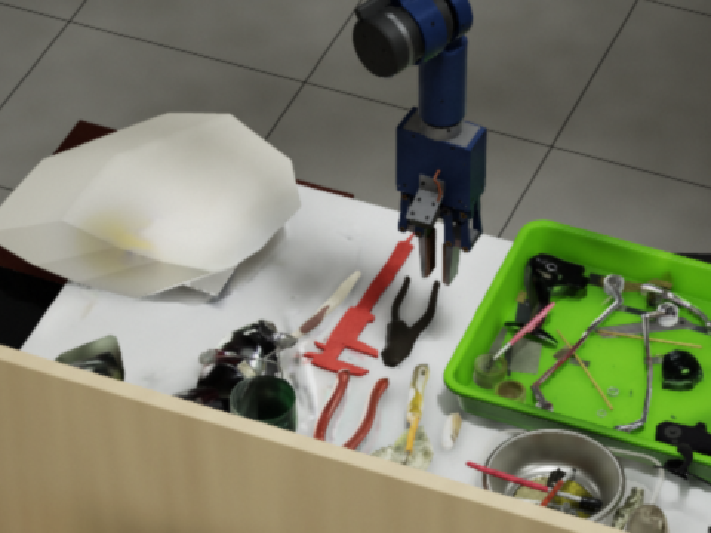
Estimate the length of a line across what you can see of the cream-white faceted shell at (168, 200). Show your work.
Physical span ≈ 31.7 cm
Endpoints: (14, 253), (290, 159)
Apparent span = √((290 - 14)² + (253 - 159)²) = 292 px
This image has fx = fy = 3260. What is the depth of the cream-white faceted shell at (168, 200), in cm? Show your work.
Depth = focal length × physical span / apparent span = 3260 × 31.7 / 292 = 353.9 cm
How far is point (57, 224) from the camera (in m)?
3.503
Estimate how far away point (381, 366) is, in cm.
341.8
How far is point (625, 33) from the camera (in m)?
5.067
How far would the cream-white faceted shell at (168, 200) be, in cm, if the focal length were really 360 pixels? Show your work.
Depth = focal length × physical span / apparent span = 360 × 31.7 / 292 = 39.1 cm
